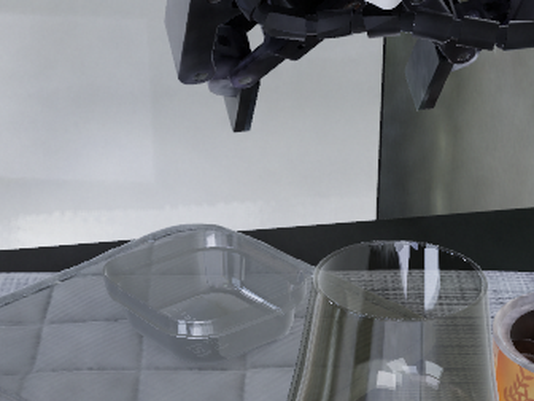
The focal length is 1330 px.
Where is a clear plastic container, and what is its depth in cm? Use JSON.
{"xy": [166, 296], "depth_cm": 73.2}
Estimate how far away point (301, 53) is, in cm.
49.4
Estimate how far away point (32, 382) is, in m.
0.662
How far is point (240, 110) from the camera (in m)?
0.533
